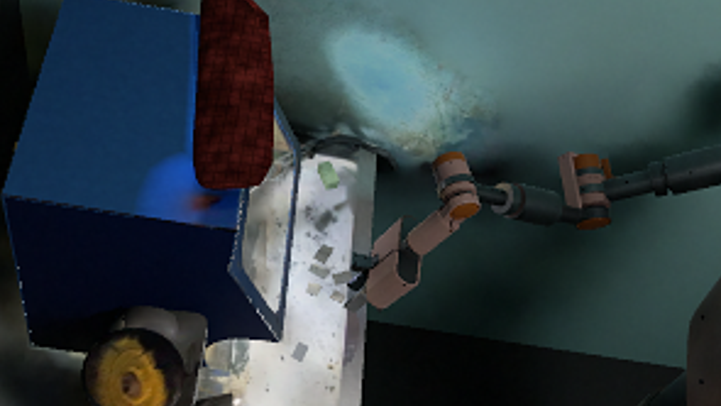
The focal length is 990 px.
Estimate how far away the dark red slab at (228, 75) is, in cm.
144.0
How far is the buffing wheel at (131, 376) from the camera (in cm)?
131.1
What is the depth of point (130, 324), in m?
1.46
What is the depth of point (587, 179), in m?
1.72
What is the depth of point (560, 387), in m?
2.61
